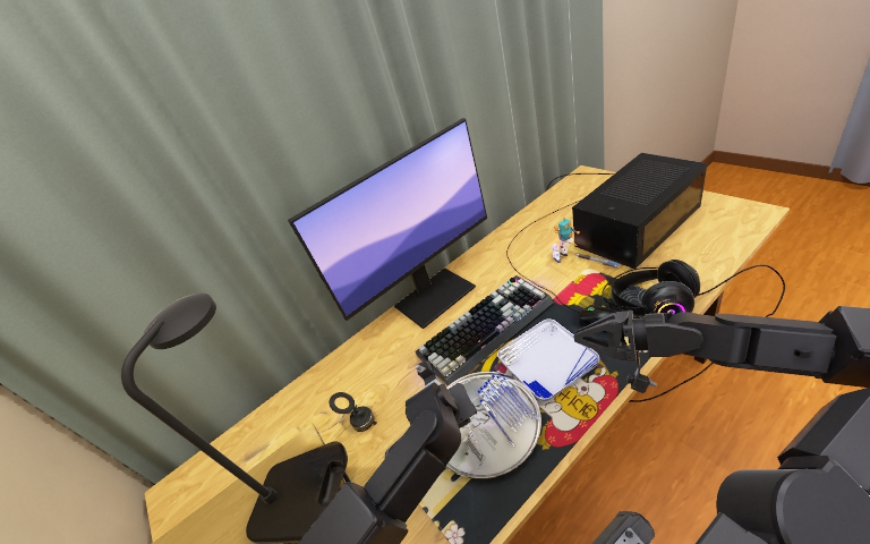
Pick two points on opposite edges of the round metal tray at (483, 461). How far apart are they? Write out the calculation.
True span ≈ 24.7 cm
Edges: (493, 371), (493, 477)
Span in the image = 477 − 371 = 106 px
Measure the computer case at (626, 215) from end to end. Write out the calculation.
True span ≈ 39.8 cm
Edges: (589, 251), (686, 159)
Span in the image = √((686 − 589)² + (251 − 159)²) = 134 px
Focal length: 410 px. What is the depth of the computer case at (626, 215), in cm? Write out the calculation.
Distance = focal length × true span / span in the image = 410 × 39.8 / 134 = 121.8 cm
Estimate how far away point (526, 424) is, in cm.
90.1
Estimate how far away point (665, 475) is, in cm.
143.0
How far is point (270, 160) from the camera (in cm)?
99.6
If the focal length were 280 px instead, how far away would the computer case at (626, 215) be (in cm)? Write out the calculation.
Distance = focal length × true span / span in the image = 280 × 39.8 / 134 = 83.2 cm
